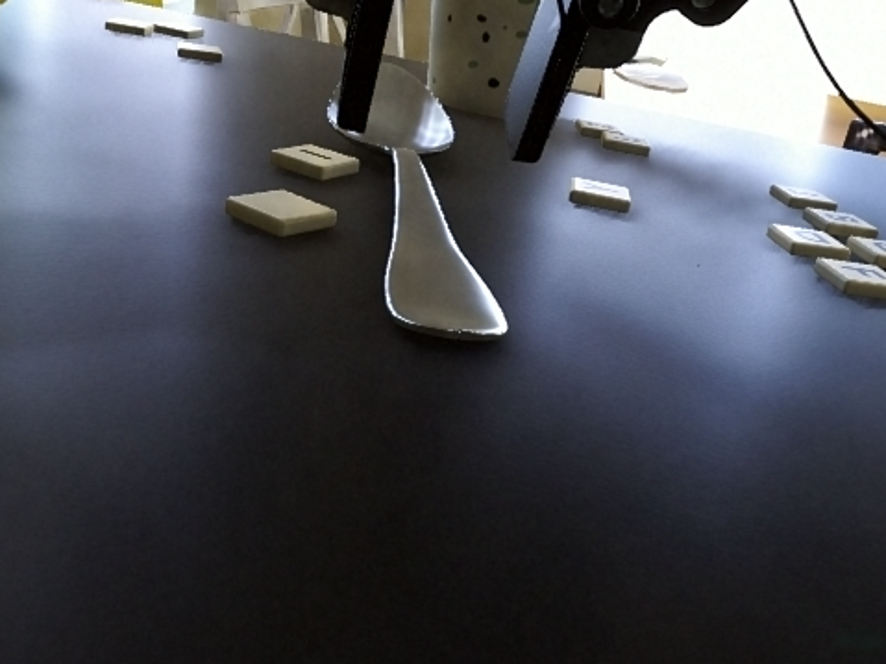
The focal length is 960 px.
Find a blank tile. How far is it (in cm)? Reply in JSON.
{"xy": [285, 213], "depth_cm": 21.9}
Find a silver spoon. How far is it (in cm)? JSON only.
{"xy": [446, 300], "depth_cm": 19.1}
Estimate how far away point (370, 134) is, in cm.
32.1
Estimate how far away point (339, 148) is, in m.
0.311
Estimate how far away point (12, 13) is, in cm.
45.4
